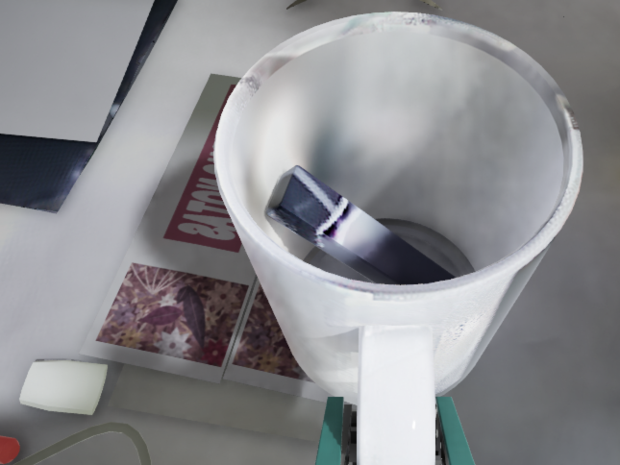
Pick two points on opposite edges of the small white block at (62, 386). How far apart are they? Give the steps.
Physical size: about 2.6 cm
Opposite edges: (60, 412), (65, 360)
Apparent size = sqrt((65 - 60)^2 + (412 - 360)^2) = 52 px
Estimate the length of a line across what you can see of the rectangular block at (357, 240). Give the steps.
Physical size: about 1.8 cm
Opposite edges: (342, 262), (373, 218)
Apparent size = sqrt((373 - 342)^2 + (262 - 218)^2) = 54 px
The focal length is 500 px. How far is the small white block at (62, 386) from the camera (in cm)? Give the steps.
Depth = focal length * physical size / apparent size = 500 * 2.6 / 52 = 25.0 cm
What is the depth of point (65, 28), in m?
0.37
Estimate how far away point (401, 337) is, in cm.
10.7
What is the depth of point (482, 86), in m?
0.14
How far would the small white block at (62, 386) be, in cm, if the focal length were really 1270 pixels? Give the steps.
Depth = focal length * physical size / apparent size = 1270 * 2.6 / 52 = 63.5 cm
